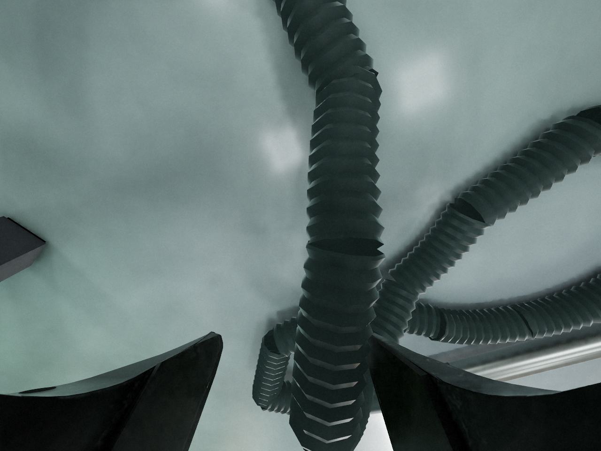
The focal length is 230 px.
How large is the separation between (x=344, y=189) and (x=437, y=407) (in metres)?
0.076

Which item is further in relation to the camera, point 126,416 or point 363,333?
point 363,333

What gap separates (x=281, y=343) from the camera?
9.50 inches

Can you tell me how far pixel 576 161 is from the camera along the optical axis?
16.2cm

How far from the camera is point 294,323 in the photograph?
0.818 ft

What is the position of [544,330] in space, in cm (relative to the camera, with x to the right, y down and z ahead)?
(24.6, 10.6, 23.0)

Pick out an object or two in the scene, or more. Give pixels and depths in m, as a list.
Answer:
- dark vacuum hose (337, 154): 0.104 m

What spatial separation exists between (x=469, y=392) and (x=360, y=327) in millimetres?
45

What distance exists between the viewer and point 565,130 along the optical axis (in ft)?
0.540

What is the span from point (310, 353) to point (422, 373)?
4.5 cm

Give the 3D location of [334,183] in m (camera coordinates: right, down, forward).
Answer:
(0.015, -0.018, 0.099)

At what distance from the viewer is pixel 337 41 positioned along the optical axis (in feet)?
0.372

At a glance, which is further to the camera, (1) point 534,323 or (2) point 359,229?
(1) point 534,323

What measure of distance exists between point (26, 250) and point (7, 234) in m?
0.021

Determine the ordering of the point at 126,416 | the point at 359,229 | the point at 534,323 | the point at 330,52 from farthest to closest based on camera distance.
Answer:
the point at 534,323
the point at 330,52
the point at 359,229
the point at 126,416

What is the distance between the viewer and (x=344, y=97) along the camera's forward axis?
0.361ft

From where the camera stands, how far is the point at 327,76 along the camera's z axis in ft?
0.386

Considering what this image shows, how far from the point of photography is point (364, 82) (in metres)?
0.115
